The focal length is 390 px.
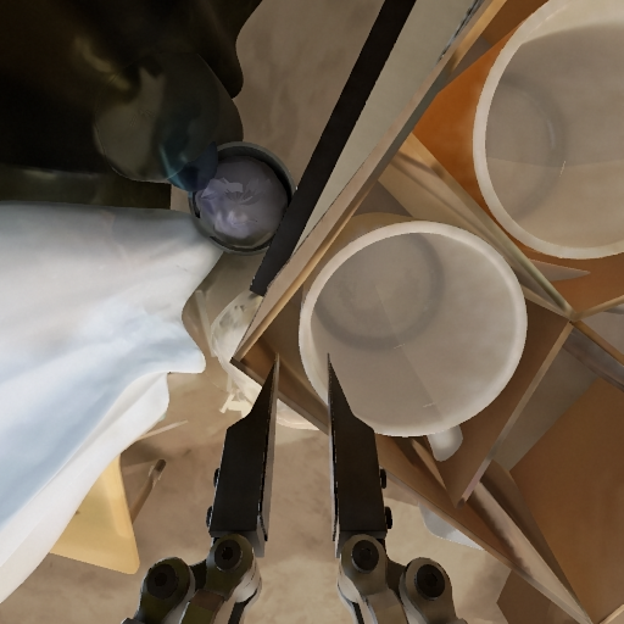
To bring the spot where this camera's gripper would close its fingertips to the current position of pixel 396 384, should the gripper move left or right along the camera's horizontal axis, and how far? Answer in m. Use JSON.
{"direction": "right", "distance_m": 0.045}

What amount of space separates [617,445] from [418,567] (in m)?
0.197

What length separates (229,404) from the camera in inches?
46.53

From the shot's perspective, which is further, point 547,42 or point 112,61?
point 112,61

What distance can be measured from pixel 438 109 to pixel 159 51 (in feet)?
2.060

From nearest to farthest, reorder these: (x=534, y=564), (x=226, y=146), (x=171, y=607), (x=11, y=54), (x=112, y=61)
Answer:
(x=171, y=607) → (x=534, y=564) → (x=11, y=54) → (x=112, y=61) → (x=226, y=146)

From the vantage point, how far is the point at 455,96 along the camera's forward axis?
0.489 ft

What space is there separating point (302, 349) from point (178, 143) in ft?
2.089

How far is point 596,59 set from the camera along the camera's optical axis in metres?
0.157

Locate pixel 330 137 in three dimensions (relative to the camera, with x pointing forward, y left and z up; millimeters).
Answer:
(331, -16, 149)

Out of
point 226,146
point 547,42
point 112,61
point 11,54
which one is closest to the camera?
point 547,42

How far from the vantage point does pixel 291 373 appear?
0.536ft

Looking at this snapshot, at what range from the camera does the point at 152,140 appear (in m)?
0.654

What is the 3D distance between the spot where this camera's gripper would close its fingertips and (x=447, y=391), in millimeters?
72

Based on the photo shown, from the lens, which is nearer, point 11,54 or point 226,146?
point 11,54

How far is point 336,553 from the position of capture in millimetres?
99

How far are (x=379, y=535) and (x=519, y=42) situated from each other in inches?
5.63

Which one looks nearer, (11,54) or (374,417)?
(374,417)

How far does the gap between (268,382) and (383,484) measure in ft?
0.147

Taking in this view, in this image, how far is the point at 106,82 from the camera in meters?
0.626

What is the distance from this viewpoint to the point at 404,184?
17.2cm

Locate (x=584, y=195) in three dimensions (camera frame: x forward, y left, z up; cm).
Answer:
(18.1, -12.7, 5.4)

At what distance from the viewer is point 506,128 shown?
205 mm

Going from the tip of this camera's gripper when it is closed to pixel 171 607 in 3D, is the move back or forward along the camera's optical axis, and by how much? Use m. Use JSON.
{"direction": "back", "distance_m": 0.063}

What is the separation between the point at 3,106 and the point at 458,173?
55.4 centimetres

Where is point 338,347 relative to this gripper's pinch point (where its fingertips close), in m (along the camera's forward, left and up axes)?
(0.079, -0.018, -0.005)

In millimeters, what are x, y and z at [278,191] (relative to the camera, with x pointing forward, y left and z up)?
(770, 66, 238)
